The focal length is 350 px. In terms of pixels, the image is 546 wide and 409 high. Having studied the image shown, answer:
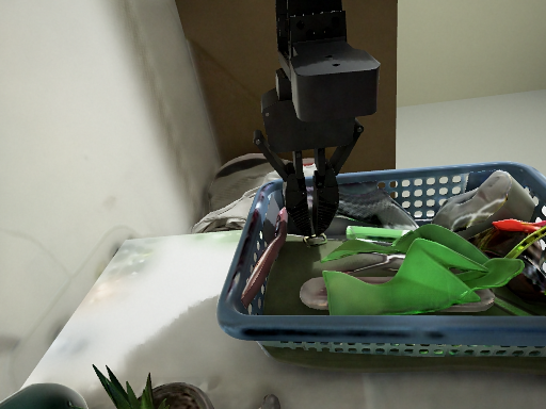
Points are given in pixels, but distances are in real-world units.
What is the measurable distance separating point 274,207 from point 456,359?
0.754 feet

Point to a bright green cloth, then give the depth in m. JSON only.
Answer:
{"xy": [431, 293], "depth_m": 0.250}

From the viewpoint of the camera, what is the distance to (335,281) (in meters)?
0.276

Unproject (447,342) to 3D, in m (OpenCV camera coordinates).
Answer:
(0.108, 0.085, 0.215)

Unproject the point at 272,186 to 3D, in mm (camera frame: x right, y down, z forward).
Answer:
(-1, -21, 414)

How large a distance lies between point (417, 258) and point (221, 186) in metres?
0.631

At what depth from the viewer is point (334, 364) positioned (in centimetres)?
27.4

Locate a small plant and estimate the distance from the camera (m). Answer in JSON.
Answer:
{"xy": [186, 401], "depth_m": 0.217}

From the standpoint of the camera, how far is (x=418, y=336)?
0.713 feet

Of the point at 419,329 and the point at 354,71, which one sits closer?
the point at 354,71

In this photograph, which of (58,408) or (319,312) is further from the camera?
(319,312)

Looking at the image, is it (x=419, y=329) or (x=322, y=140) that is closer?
(x=419, y=329)

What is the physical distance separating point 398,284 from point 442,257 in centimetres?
3.8

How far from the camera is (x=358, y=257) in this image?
36.5 centimetres

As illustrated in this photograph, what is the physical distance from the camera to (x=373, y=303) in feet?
0.867

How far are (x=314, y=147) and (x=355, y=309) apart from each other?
0.143m

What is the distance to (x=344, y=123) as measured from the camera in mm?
302

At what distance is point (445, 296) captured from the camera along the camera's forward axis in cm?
24.3

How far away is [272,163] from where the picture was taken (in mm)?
334
